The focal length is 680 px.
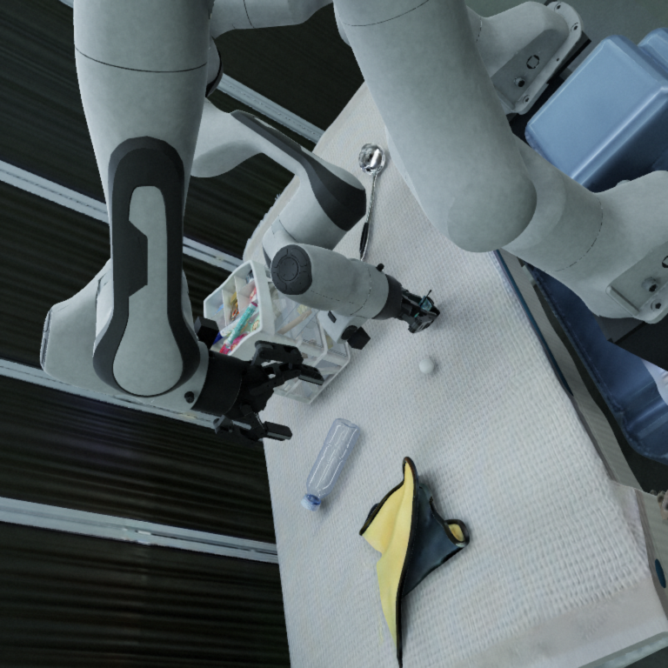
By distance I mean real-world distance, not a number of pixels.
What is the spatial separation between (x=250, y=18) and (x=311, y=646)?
1070mm

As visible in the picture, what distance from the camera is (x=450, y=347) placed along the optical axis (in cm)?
115.3

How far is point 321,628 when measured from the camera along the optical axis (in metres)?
1.20

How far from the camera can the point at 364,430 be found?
4.190ft

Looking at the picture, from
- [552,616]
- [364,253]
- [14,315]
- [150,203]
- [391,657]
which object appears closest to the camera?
[150,203]

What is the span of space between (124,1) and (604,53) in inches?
31.23

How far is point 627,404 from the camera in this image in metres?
1.25

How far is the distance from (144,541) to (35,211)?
98.3cm

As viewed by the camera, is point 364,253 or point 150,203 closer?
point 150,203

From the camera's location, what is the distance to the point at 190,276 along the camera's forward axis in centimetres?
220.5

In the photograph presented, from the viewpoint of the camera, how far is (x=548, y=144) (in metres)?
1.07

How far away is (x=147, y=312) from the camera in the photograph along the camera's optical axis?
614mm

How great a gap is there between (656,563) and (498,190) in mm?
476

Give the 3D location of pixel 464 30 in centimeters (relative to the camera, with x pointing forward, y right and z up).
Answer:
(60.8, 11.6, 27.1)

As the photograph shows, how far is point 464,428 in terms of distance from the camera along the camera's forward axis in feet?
3.51

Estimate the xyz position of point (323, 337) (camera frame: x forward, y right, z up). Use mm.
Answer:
(1374, -22, -6)

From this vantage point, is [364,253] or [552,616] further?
[364,253]
